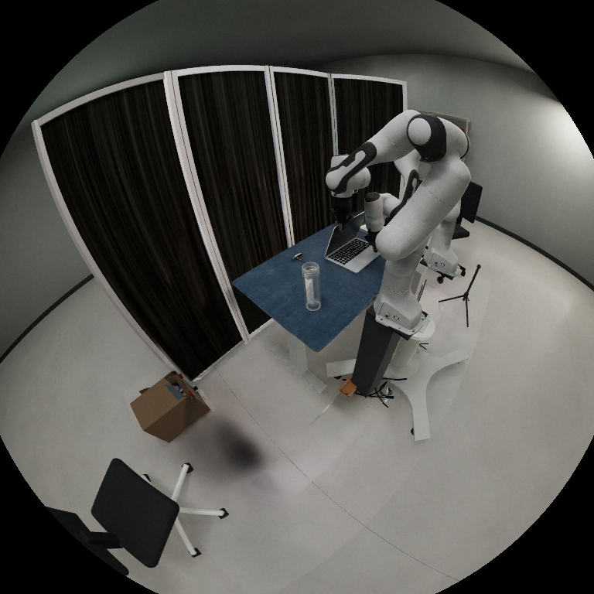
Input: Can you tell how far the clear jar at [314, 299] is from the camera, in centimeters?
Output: 85.9 centimetres.
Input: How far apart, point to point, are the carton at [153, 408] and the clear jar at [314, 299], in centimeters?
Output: 111.9 centimetres.
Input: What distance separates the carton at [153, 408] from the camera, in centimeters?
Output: 101.9 centimetres.
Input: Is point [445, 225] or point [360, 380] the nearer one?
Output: Point [445, 225].
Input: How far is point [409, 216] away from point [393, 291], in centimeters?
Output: 29.2 centimetres.
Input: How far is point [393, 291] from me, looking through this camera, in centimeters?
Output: 74.2 centimetres.
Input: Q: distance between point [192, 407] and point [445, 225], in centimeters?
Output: 171.2 centimetres.
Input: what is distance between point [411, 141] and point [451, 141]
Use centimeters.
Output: 9.8 centimetres.
